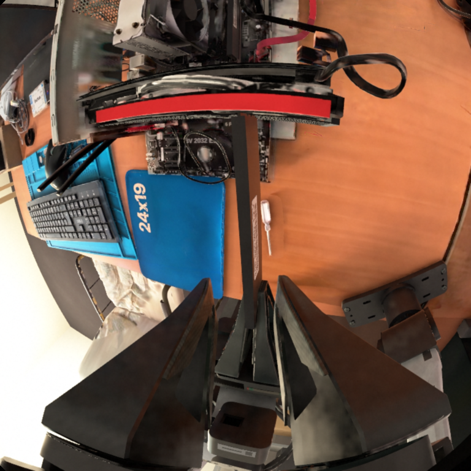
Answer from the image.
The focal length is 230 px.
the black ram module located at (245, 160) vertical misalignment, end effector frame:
Up by 0.05 m.
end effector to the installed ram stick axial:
0.20 m.
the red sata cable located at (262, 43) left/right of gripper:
Right.
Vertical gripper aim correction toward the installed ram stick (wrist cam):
Up.
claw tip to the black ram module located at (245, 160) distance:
0.06 m.
